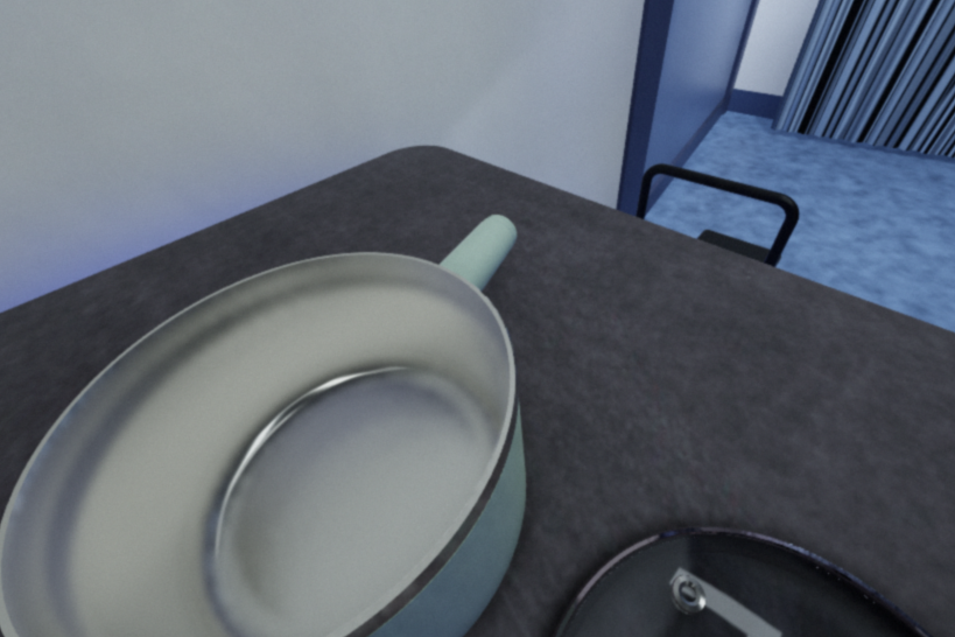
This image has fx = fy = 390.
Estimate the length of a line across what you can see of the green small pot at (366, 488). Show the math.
True size ~ 15.7 cm
Edges: (20, 478), (524, 458)
Size in the image = sqrt((524 - 20)**2 + (478 - 458)**2) = 504 px
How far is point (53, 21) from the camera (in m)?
0.280
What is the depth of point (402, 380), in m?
0.237
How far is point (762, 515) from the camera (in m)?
0.178
